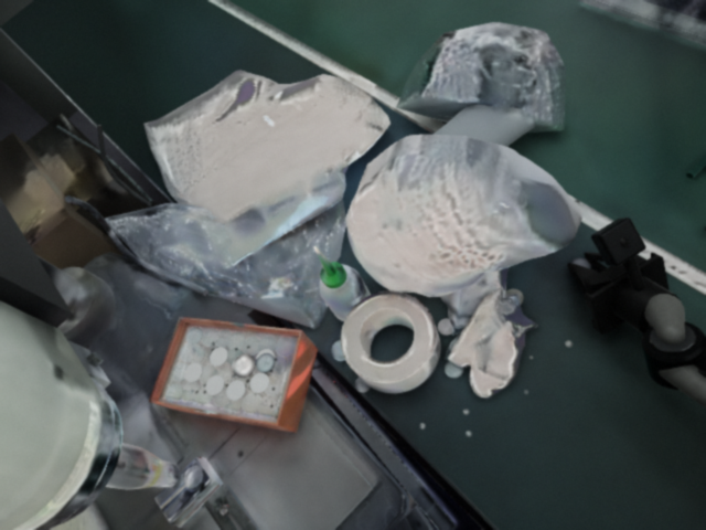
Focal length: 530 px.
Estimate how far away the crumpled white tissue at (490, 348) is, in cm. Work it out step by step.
Real span: about 12.1 cm
Edges: (468, 379), (521, 308)
Span in pixels = sqrt((521 - 468)^2 + (379 - 308)^2) = 89 px
Distance = focal length * real span / span in pixels = 530 * 12.1 / 89 = 72.1 cm
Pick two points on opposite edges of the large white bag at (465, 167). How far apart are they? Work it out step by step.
Real span: about 25.7 cm
Edges: (403, 138), (580, 221)
Span in pixels = sqrt((580 - 403)^2 + (221 - 138)^2) = 195 px
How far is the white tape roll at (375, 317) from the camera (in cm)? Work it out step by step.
Real span: about 13.8 cm
Edges: (371, 294), (409, 390)
Span in pixels = sqrt((409 - 371)^2 + (390 - 294)^2) = 103 px
Distance = focal length * real span / span in pixels = 530 * 13.8 / 103 = 71.0 cm
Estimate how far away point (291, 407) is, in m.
0.670
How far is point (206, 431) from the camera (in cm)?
73.1
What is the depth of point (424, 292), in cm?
67.7
